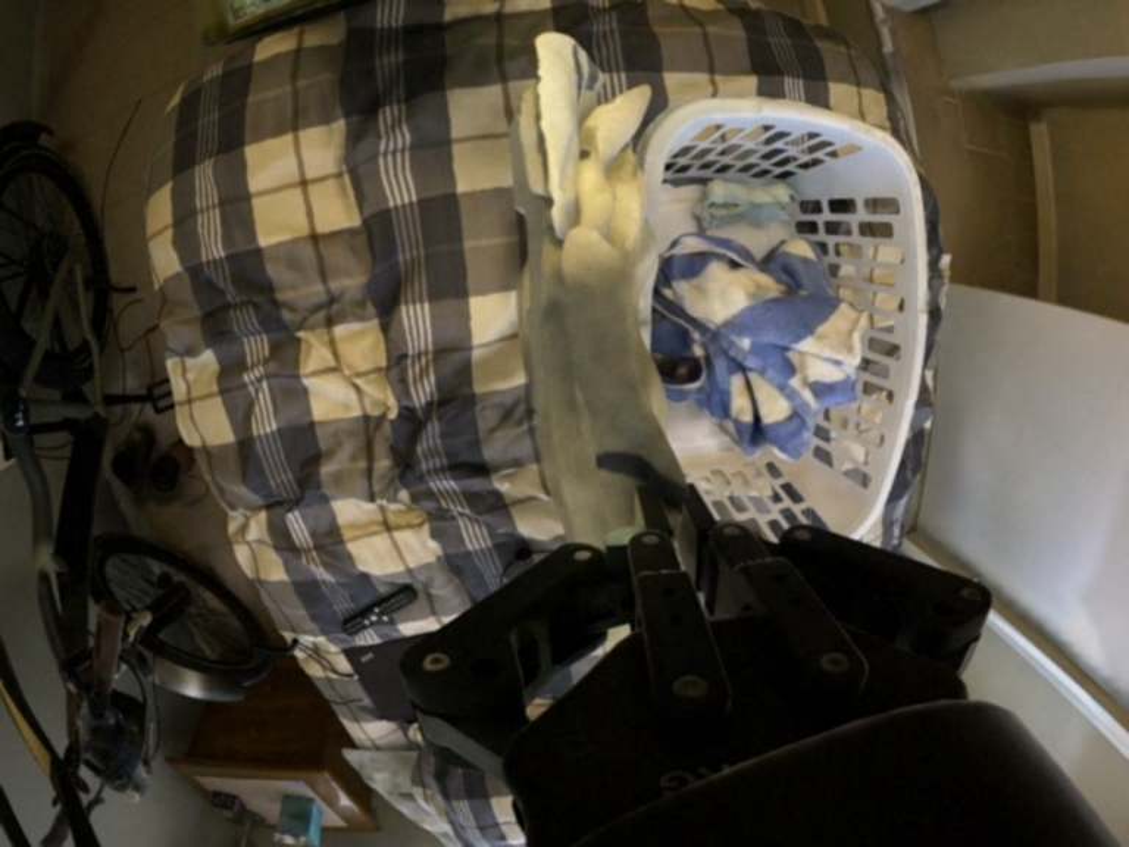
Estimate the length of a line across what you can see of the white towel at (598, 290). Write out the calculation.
Actual size ≈ 10.3 cm
Endpoints: (516, 298), (653, 285)
Apparent size = √((653 − 516)² + (298 − 285)²) = 138 px
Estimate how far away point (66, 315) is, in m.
1.020
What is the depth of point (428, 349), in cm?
67.6
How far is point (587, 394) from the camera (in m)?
0.165
